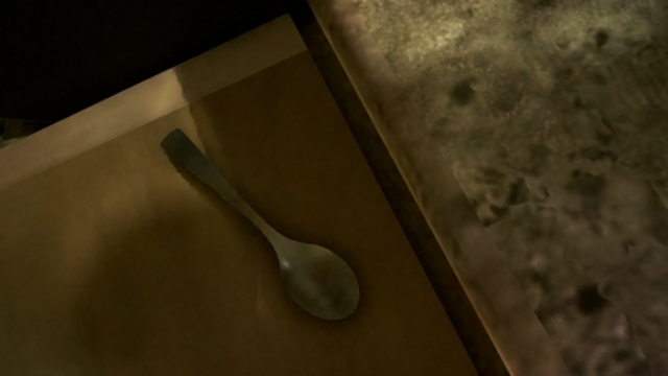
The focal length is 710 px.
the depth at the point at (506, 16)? About 317 mm.
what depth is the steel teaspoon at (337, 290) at About 368 mm.
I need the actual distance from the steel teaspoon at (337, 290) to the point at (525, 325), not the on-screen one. About 130 mm.
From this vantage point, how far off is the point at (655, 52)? About 294 mm.
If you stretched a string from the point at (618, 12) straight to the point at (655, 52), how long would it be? About 26 mm.
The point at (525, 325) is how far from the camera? About 256 mm.
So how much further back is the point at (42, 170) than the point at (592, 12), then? About 141 mm.
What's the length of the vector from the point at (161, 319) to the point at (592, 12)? About 267 mm.
